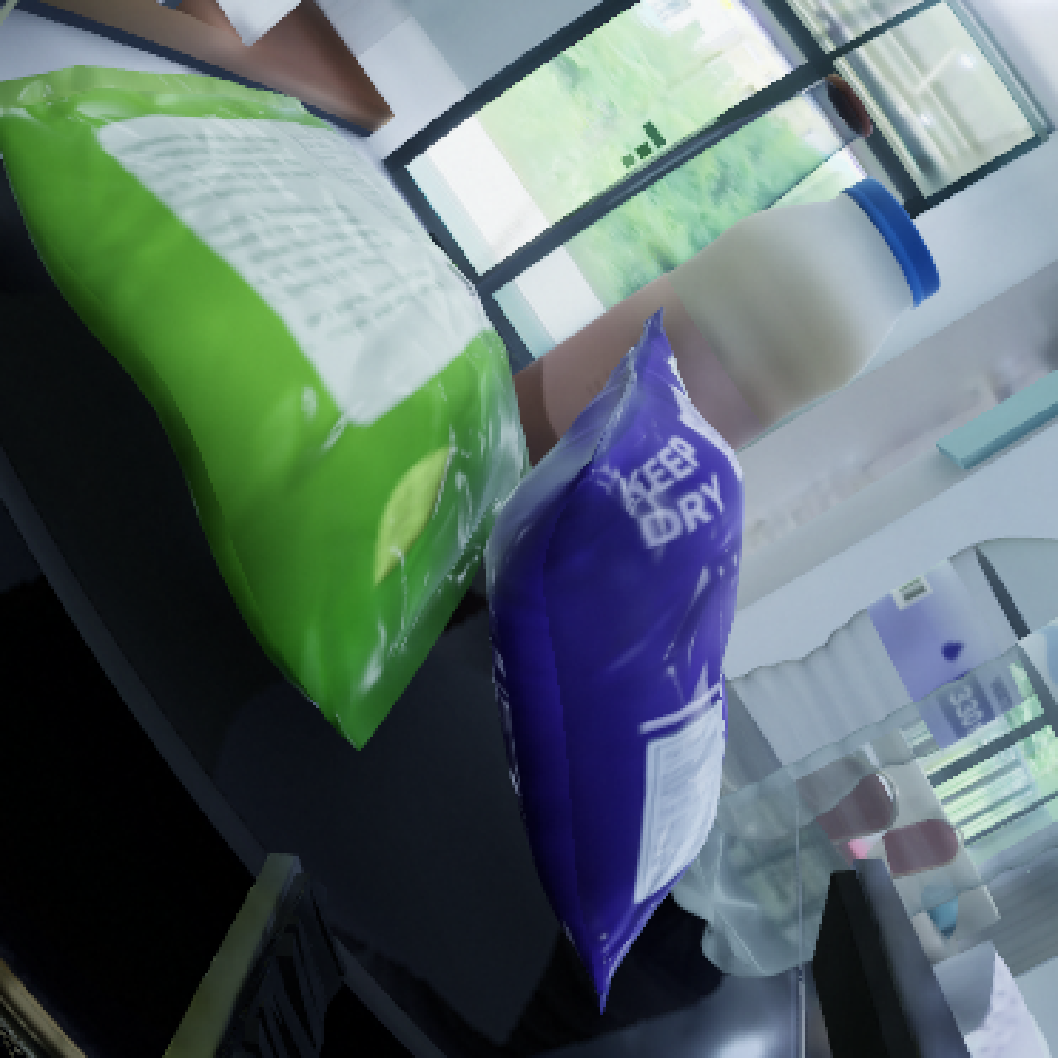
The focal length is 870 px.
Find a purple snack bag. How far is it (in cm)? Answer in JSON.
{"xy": [647, 641], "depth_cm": 15.5}
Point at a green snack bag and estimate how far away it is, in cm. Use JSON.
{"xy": [354, 422], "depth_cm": 13.0}
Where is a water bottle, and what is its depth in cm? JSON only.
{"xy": [1056, 735], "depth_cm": 20.3}
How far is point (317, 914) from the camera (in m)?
0.101
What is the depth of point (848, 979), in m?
0.090
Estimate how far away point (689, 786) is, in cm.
17.2
